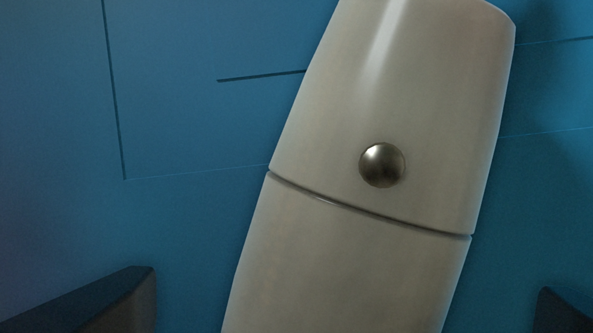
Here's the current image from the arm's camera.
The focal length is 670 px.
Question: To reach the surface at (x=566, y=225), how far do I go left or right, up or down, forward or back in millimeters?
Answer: right by 45, up by 5, forward by 24

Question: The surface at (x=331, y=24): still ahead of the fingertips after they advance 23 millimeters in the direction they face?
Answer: No.

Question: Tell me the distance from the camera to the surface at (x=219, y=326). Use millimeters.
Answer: 133

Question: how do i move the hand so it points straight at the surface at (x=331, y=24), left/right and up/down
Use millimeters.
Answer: left by 3, up by 45

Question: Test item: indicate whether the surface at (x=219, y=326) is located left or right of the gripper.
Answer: left

